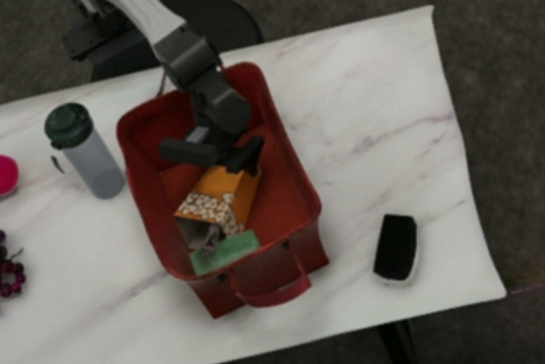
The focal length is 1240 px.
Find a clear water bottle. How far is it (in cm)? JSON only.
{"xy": [98, 160], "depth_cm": 210.6}
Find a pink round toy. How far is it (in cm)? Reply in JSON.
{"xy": [0, 178], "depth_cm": 220.3}
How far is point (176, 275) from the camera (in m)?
1.86
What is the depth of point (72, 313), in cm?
207.8
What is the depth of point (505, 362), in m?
2.62
